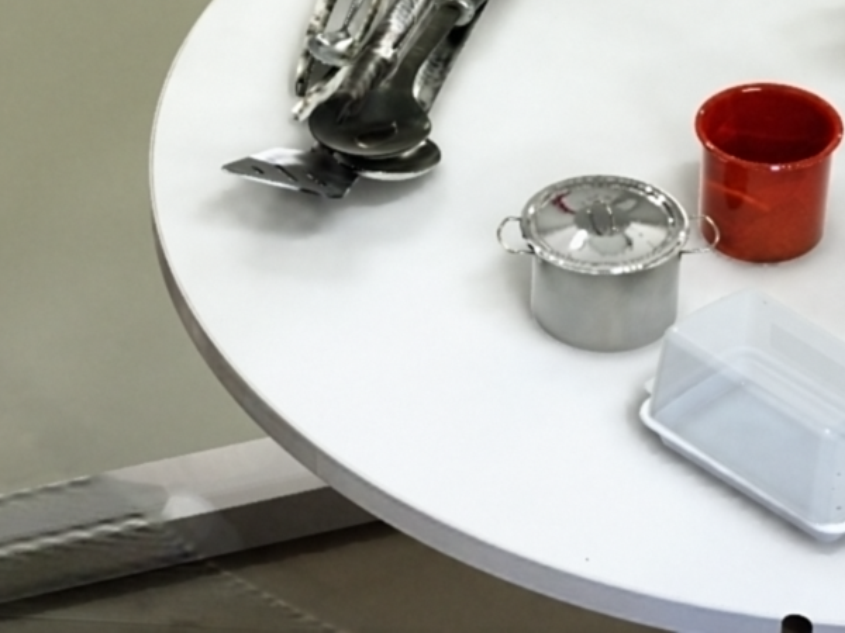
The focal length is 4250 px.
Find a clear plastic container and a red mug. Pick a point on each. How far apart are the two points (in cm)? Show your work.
Clear plastic container: pixel (724, 394), depth ≈ 243.8 cm
Red mug: pixel (765, 187), depth ≈ 261.5 cm
Gap across the image ≈ 12.2 cm
Depth gap = 261.5 − 243.8 = 17.7 cm
Total distance = √(gap across the image² + depth gap²) = √(12.2² + 17.7²) = 21.5 cm
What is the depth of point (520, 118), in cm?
278.3
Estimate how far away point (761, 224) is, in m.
2.631
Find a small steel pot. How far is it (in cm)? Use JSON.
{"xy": [623, 327], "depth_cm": 256.6}
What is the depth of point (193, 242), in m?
2.673
